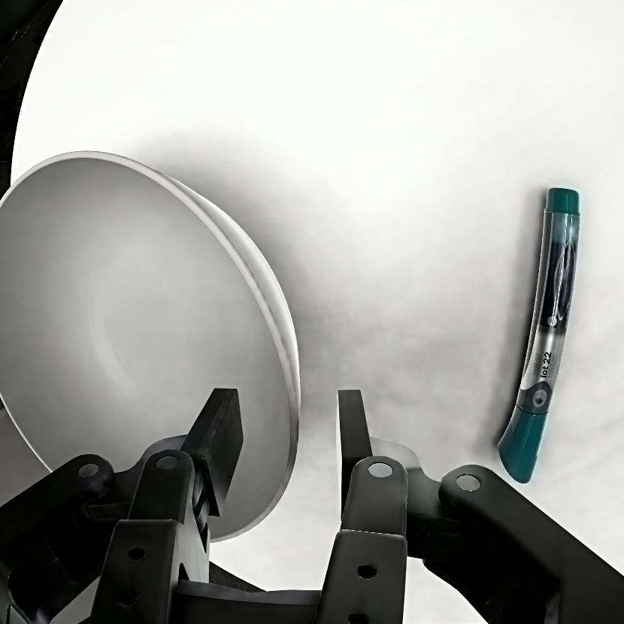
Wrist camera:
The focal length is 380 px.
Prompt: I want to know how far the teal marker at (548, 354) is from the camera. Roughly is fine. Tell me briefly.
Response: Roughly 0.13 metres from the viewpoint.

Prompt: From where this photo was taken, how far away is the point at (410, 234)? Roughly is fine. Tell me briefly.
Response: I'd say 0.15 metres.

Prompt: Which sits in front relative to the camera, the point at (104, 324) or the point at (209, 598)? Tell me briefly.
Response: The point at (209, 598) is the nearer one.

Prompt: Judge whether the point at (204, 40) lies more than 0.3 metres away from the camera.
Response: no

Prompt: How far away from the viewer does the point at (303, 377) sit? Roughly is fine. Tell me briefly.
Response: Somewhere near 0.18 metres.

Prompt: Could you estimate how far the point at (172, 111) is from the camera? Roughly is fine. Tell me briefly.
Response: About 0.16 metres from the camera.

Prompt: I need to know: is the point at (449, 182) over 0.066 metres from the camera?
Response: yes

